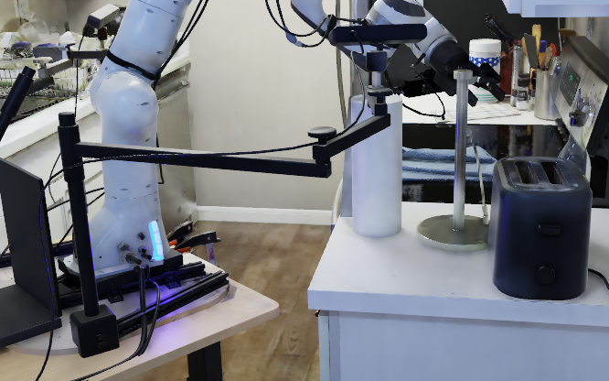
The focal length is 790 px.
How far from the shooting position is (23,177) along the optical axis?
4.695 ft

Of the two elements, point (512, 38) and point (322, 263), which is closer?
point (322, 263)

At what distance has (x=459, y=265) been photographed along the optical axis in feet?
4.83

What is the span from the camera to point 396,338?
4.656 feet

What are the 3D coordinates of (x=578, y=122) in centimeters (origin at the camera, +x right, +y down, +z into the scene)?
(51.8, -12.9, 147.8)

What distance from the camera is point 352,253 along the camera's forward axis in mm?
1543

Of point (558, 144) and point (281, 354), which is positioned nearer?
point (558, 144)

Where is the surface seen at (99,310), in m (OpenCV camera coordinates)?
(-0.364, 0.212, 1.400)

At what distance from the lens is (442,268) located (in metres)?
1.46

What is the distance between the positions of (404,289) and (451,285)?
0.280 ft

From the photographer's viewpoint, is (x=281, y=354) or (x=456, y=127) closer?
(x=456, y=127)

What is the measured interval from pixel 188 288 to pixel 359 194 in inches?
15.45

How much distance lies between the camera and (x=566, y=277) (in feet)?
4.28

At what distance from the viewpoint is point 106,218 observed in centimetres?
160.8

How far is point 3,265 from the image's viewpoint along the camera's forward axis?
5.720 ft

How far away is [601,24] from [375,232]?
45.35 inches

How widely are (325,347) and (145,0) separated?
29.35 inches
